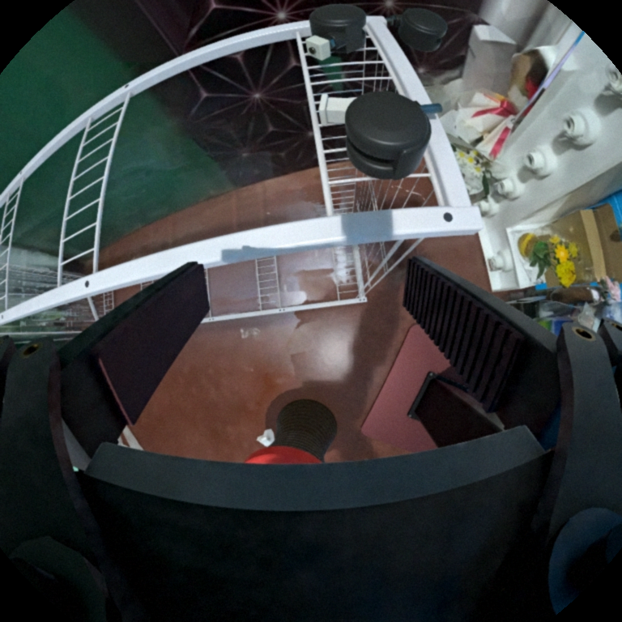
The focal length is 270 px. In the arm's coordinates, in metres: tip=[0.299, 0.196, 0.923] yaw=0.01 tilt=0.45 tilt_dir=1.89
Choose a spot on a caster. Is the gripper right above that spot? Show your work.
Caster: pixel (377, 124)
Going straight down, the gripper lands at: (338, 307)
Gap right in the image ≈ 0.041 m
Gap up in the image ≈ 0.085 m
Image right, in the arm's axes = (cos(yaw), sin(yaw)) = (cos(0.01), sin(0.01)) = (1.000, 0.010)
Image up, in the arm's axes = (-sin(yaw), cos(yaw)) = (-0.010, 1.000)
Move = gap right · image right + gap up · image up = 0.041 · (1.000, 0.010) + 0.085 · (-0.010, 1.000) = (0.040, 0.085) m
Target = tip + move = (0.299, 0.196) + (0.040, 0.085) = (0.339, 0.281) m
Length of the move = √(0.040² + 0.085²) = 0.094 m
Lined up (within 0.02 m)? 0.094 ≥ 0.02, so no
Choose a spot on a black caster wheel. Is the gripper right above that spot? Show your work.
Black caster wheel: pixel (330, 30)
Going straight down, the gripper lands at: (338, 307)
Gap right in the image ≈ 0.023 m, ignoring height (the point only appears left of the landing spot because of the viewpoint)
Gap up in the image ≈ 0.225 m
Image right, in the arm's axes = (cos(yaw), sin(yaw)) = (cos(0.01), sin(0.01)) = (1.000, 0.010)
Image up, in the arm's axes = (-sin(yaw), cos(yaw)) = (-0.010, 1.000)
Move = gap right · image right + gap up · image up = 0.023 · (1.000, 0.010) + 0.225 · (-0.010, 1.000) = (0.021, 0.225) m
Target = tip + move = (0.299, 0.196) + (0.021, 0.225) = (0.320, 0.421) m
Length of the move = √(0.021² + 0.225²) = 0.226 m
Lined up (within 0.02 m)? 0.226 ≥ 0.02, so no
